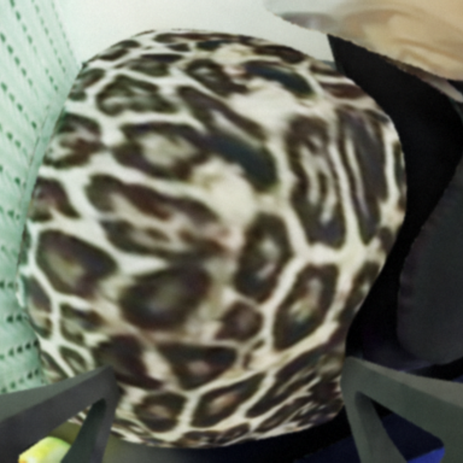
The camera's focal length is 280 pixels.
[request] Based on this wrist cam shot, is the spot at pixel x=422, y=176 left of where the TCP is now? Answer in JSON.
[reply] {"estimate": false}
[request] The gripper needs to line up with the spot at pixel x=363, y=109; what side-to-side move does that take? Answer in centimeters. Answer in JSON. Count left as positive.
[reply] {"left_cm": -5.4}
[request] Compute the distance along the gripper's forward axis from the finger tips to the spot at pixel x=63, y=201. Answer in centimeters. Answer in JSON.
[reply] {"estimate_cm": 1.2}
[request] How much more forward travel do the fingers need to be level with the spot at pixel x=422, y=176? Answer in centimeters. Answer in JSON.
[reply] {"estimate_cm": 1.9}
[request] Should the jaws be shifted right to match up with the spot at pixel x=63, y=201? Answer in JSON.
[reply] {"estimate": false}
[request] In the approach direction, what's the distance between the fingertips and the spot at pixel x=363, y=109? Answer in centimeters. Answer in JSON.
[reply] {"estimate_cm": 1.9}
